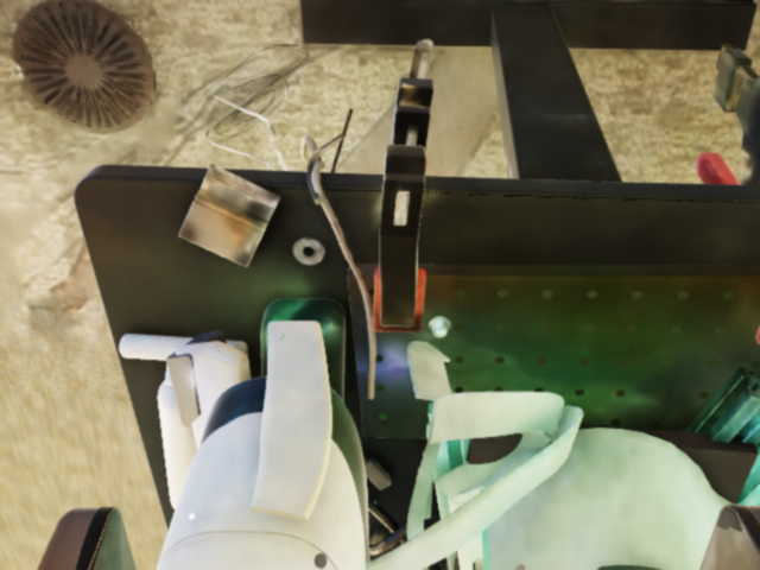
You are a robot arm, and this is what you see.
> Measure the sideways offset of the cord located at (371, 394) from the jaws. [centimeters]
Left: 1.1 cm
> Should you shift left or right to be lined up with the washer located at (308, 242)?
Left
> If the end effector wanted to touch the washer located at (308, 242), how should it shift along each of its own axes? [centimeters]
Left: 4.8 cm, then down: 12.9 cm, then forward: 31.5 cm
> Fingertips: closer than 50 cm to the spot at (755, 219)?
Yes
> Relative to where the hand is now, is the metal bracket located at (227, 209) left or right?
Left
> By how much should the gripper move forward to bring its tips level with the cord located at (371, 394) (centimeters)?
29.8 cm
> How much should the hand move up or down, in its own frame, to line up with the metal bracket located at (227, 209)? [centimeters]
Down: 10.3 cm
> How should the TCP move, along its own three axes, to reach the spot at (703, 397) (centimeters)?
Right: 19.8 cm, then down: 22.5 cm, then forward: 28.8 cm
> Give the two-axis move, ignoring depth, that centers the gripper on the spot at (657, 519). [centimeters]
Right: 14.5 cm, then down: 24.0 cm
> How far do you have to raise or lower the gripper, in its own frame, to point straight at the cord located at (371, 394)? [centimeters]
Down: 23.1 cm
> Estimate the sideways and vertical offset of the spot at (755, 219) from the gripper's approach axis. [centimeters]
Right: 20.2 cm, then down: 10.4 cm
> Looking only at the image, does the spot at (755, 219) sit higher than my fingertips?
Yes
